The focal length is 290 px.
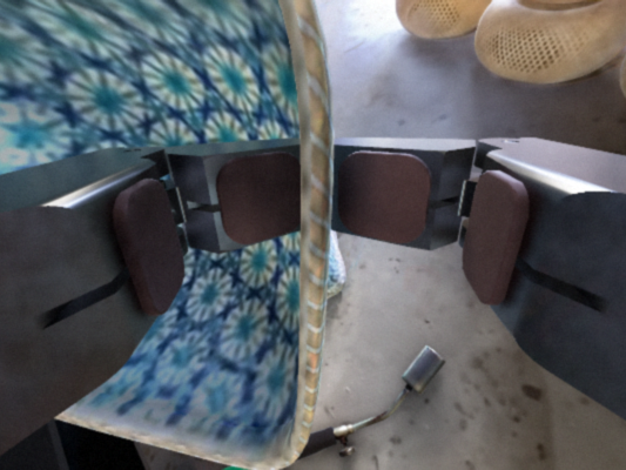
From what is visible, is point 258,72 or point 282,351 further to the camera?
point 282,351

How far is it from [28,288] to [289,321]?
0.515ft

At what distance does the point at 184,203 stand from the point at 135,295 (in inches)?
1.68

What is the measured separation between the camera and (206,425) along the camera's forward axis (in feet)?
0.521

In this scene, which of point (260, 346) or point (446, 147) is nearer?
point (446, 147)

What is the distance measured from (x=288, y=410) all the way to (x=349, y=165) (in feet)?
0.424

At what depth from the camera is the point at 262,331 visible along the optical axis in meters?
0.202

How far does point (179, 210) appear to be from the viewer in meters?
0.098

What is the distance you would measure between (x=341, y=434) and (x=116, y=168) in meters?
0.542

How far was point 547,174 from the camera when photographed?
5.3 centimetres

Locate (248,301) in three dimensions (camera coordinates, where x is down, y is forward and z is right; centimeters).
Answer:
(4.9, 21.8, -4.7)

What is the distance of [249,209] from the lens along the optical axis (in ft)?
0.323

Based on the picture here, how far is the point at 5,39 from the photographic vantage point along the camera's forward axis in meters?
0.152

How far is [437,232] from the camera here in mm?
96

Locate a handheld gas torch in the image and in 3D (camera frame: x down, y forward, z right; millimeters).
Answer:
(419, 381), at (238, 472, 176)

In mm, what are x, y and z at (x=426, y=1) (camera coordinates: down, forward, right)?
(-713, 883, 350)

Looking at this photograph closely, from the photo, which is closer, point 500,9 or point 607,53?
point 607,53

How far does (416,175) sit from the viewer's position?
8.8 centimetres
